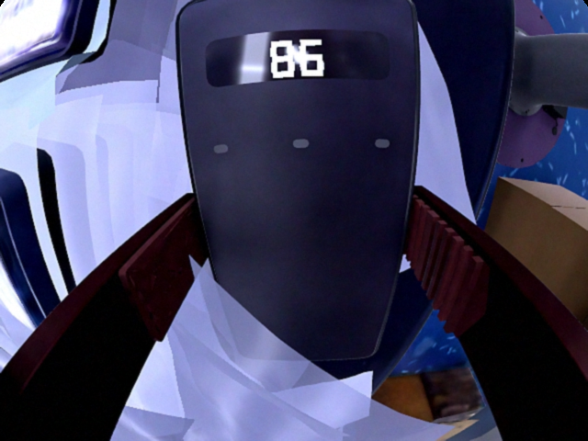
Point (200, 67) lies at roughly 5.3 centimetres from the camera.
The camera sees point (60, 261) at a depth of 6.3 centimetres.
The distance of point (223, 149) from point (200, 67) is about 2.3 centimetres.
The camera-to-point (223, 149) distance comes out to 6.2 centimetres.
